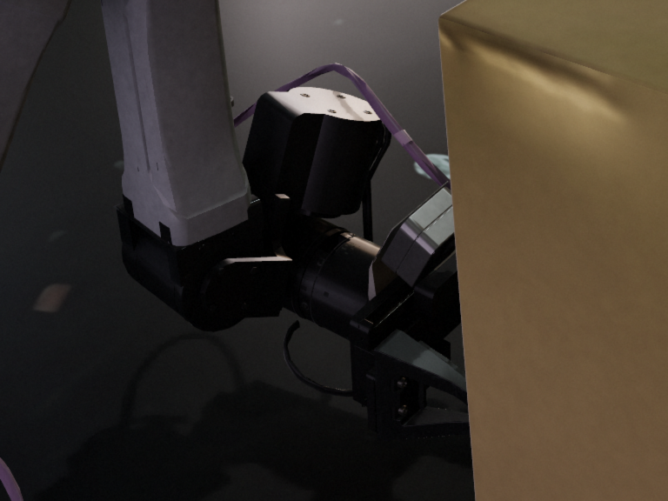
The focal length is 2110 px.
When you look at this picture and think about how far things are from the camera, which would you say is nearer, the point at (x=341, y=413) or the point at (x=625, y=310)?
Of the point at (x=625, y=310) and the point at (x=341, y=413), the one nearer the lens is the point at (x=625, y=310).
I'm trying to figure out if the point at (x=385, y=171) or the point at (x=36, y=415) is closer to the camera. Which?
Of the point at (x=385, y=171) and the point at (x=36, y=415), the one in front from the camera's view is the point at (x=36, y=415).
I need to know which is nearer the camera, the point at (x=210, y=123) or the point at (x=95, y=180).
Looking at the point at (x=210, y=123) and the point at (x=95, y=180), the camera sits closer to the point at (x=210, y=123).
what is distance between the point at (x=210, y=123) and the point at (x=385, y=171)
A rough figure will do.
The actual distance between the point at (x=210, y=123) and the point at (x=385, y=171) is close to 0.4 m.
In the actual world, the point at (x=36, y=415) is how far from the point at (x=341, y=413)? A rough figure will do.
distance from the point at (x=36, y=415) to the point at (x=341, y=413) is roughly 0.2 m
